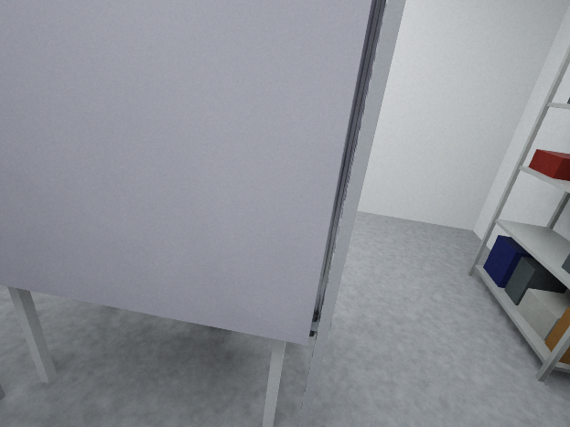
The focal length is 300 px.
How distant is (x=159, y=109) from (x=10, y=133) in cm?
38.4

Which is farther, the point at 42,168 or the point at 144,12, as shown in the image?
the point at 42,168

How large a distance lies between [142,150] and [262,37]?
0.355 metres

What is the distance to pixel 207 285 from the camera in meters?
0.814

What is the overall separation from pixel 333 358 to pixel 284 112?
138.4 centimetres

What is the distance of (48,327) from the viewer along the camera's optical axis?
61.47 inches

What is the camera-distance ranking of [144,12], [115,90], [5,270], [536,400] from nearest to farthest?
1. [144,12]
2. [115,90]
3. [5,270]
4. [536,400]

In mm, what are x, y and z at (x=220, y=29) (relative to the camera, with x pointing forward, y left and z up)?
(567, 118, 339)

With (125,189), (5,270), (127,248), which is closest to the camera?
(125,189)

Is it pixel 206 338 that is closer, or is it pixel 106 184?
pixel 106 184

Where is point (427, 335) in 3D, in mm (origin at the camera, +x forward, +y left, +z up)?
(1781, -873, -747)

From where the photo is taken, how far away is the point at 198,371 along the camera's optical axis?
141.4 cm

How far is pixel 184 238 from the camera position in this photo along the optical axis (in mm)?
763

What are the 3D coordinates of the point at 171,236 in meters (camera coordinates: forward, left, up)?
(0.767, 0.287, -0.060)

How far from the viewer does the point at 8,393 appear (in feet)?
4.080

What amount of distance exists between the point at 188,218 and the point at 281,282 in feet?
0.932

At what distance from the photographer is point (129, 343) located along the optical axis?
152.2 centimetres

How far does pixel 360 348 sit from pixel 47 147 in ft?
5.313

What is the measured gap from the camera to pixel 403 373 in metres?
1.513

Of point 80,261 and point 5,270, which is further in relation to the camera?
point 5,270

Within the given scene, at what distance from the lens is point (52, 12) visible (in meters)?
0.601

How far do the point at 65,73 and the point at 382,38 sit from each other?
0.639 metres

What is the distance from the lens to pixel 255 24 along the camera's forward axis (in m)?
0.554
